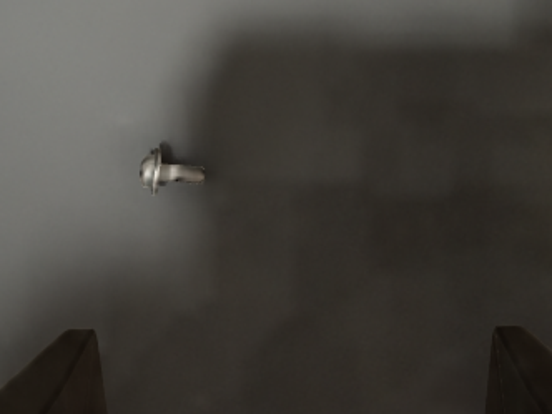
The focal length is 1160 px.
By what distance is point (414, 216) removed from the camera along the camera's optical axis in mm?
193

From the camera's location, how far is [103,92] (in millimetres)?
186

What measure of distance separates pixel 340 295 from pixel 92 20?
61 mm

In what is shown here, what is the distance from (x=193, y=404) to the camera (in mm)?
203

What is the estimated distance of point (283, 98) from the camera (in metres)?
0.186

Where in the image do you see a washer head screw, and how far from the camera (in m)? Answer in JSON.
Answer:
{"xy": [193, 173], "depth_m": 0.186}

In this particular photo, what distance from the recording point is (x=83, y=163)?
190 millimetres

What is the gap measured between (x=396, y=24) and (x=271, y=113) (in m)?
0.024

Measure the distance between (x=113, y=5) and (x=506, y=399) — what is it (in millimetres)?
100

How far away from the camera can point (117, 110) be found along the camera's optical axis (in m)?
0.187

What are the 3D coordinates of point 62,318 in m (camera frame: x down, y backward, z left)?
(0.019, -0.198, 0.037)

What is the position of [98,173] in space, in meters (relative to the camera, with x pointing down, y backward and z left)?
(-0.005, -0.190, 0.029)

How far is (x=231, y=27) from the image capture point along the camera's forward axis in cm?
18.3

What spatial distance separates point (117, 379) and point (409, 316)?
5.2 centimetres

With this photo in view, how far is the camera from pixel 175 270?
0.195 m
